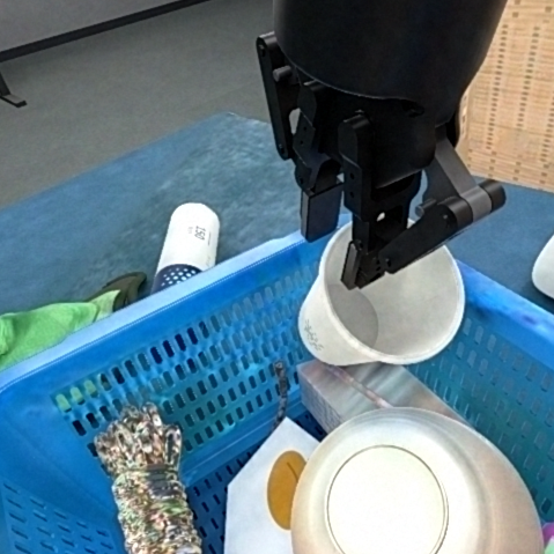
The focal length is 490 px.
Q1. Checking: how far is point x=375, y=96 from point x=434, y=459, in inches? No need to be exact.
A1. 6 inches

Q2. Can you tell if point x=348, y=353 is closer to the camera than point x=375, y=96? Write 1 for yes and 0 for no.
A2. 0

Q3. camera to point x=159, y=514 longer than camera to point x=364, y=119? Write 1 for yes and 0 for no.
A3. 1

